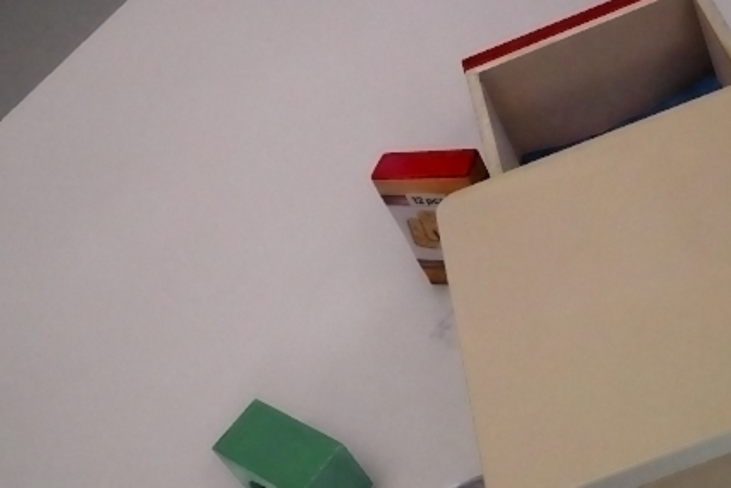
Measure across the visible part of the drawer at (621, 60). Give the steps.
True size ≈ 11.3 cm
Edges: (476, 117), (725, 21)
Apparent size = √((725 − 476)² + (117 − 21)²) = 267 px
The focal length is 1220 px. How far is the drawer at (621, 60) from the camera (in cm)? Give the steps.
Depth = focal length × true size ÷ apparent size = 1220 × 11.3 ÷ 267 = 51.6 cm
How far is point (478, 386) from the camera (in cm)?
39.2
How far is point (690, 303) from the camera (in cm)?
38.4
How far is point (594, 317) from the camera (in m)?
0.395
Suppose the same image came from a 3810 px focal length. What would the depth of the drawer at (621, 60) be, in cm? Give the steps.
Depth = focal length × true size ÷ apparent size = 3810 × 11.3 ÷ 267 = 161.2 cm
